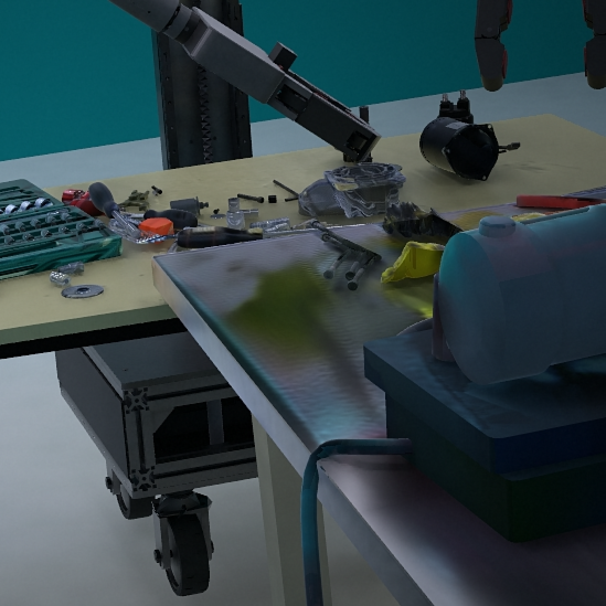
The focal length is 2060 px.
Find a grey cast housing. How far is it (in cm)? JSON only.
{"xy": [379, 193], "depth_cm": 261.0}
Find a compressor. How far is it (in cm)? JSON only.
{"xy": [488, 285], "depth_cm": 157.1}
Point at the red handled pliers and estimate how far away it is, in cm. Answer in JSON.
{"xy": [555, 202], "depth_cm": 236.9}
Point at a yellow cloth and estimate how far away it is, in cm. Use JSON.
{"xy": [412, 257], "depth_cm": 216.0}
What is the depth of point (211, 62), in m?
2.495
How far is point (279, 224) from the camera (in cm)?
256.1
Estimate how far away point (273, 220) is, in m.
2.598
